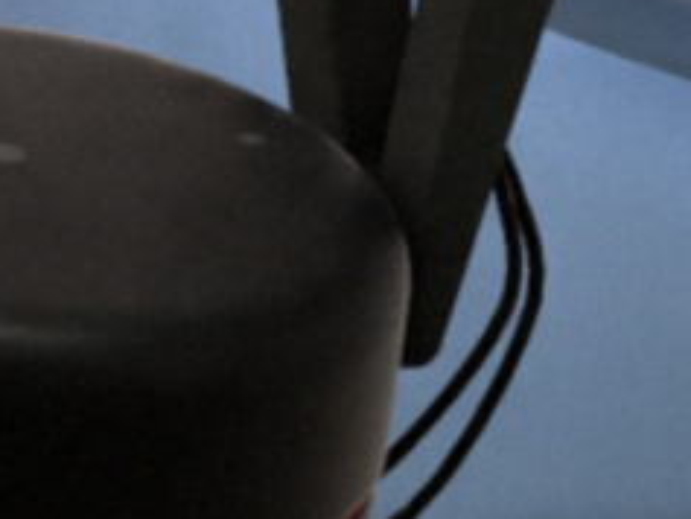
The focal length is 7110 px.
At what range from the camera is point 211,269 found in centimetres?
55.4

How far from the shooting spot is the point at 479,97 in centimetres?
57.1

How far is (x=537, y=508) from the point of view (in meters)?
1.01

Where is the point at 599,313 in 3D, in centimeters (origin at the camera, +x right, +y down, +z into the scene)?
(3.6, 0.8, 99.8)

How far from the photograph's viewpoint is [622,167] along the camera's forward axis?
0.99 meters

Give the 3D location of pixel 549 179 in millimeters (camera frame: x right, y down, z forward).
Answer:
(28, -11, 993)

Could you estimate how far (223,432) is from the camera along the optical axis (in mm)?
546

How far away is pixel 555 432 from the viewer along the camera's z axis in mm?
1005

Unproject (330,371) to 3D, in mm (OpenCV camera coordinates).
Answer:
(-1, 9, 553)

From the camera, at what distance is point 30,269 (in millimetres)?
549

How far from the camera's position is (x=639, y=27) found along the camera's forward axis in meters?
0.95

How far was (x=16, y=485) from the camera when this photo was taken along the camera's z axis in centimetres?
54.2
